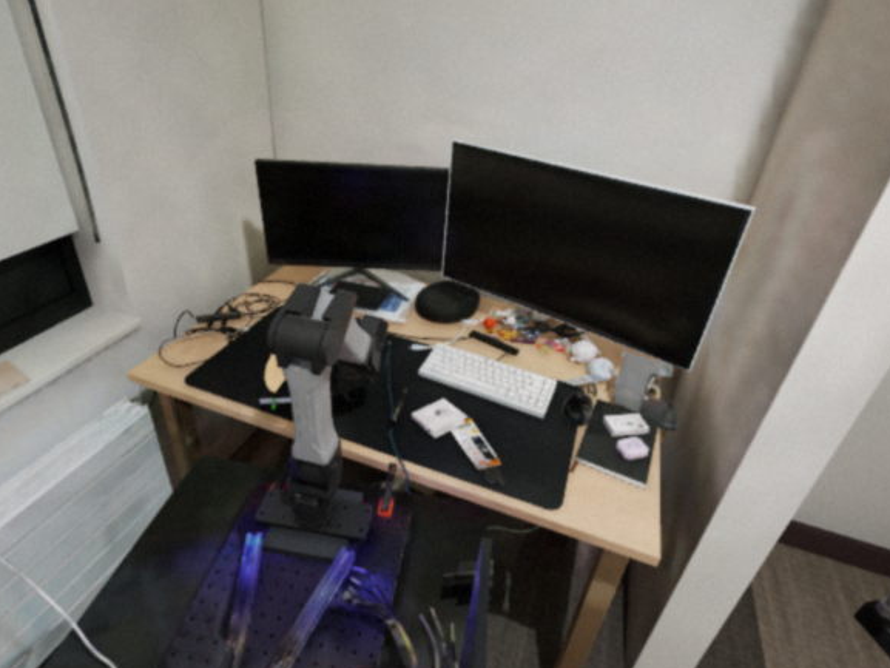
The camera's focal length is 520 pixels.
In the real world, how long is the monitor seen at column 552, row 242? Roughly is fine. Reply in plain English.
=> Roughly 0.7 m at its longest.
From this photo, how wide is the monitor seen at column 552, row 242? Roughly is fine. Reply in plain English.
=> 0.4 m wide.
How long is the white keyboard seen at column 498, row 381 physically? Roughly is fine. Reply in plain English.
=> It measures roughly 0.3 m.
